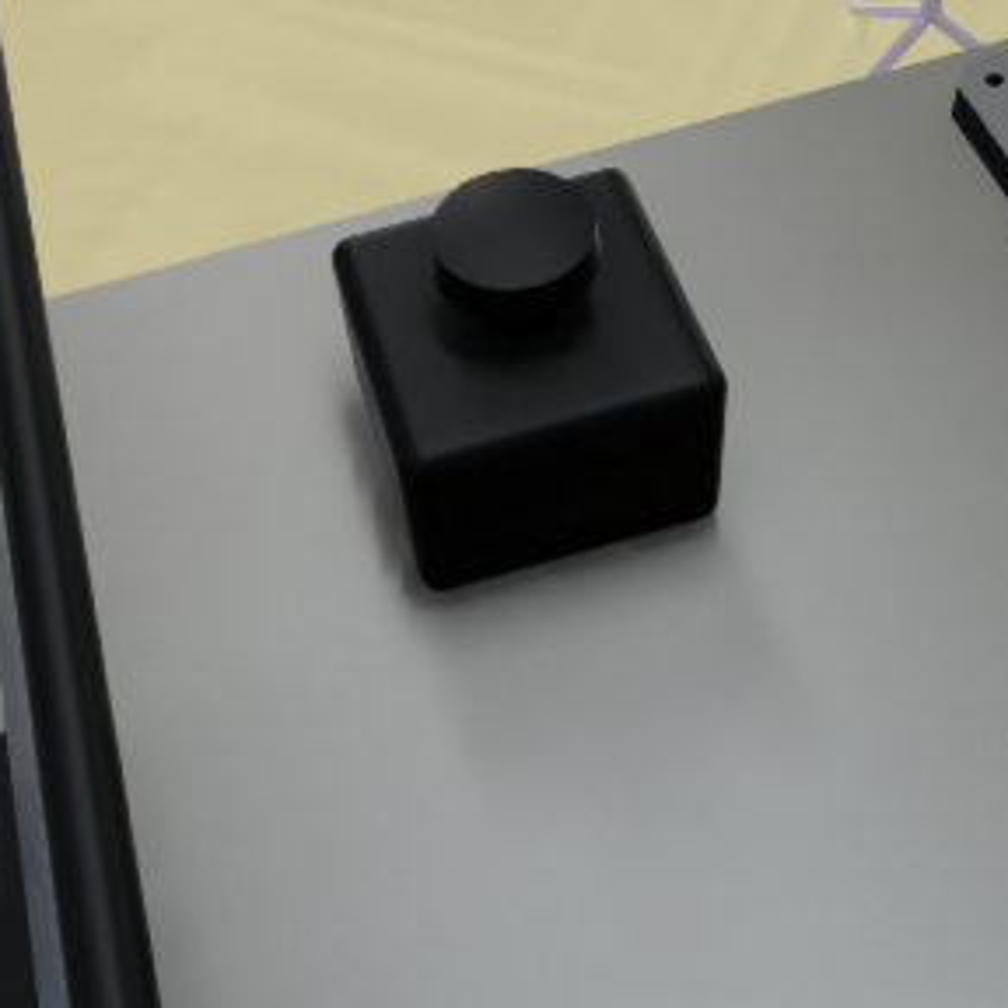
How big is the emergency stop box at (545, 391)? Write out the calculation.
True size ≈ 9.8 cm
Endpoints: (479, 175), (594, 548)
Apparent size = √((594 − 479)² + (548 − 175)²) = 390 px
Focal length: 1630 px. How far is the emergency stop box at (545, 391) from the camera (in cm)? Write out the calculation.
Depth = focal length × true size / apparent size = 1630 × 9.8 / 390 = 41.0 cm
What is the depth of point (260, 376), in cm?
46.5
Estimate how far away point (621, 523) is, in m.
0.407
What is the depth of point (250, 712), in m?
0.404
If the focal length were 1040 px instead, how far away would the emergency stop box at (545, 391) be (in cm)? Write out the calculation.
Depth = focal length × true size / apparent size = 1040 × 9.8 / 390 = 26.1 cm
